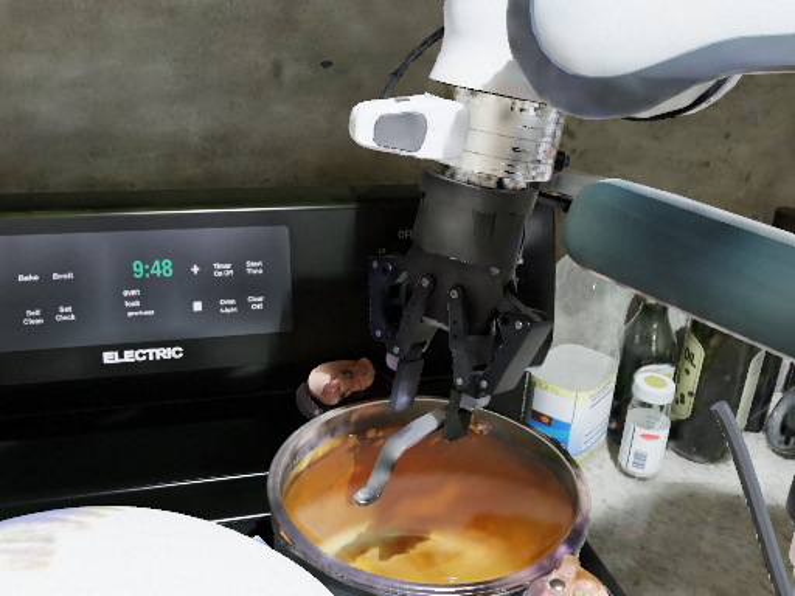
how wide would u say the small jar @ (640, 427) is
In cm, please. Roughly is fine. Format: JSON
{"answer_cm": 4}
